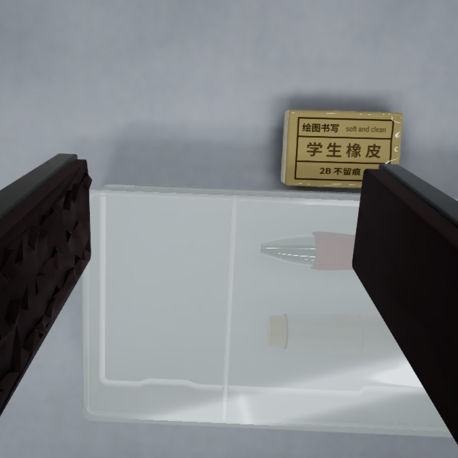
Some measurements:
Measured in the wrist cam image, the tan eraser's vertical distance from the end effector's aim line is 3mm up.
Seen from the wrist camera, the tan eraser is offset from the fingertips by 32mm right.
In gripper coordinates, the offset from the fingertips to point (273, 106) is 16mm right, 11mm up and 72mm forward.
Viewed through the wrist-mounted camera, point (129, 59) is displaced vertically from the gripper's boresight by 25mm up.
Along the tool axis, the tan eraser sits beyond the tool tip by 60mm.
In this image, point (172, 145) sits on the gripper's left.
Moving straight along its axis, the tool tip reaches the level of point (172, 145) after 70mm.
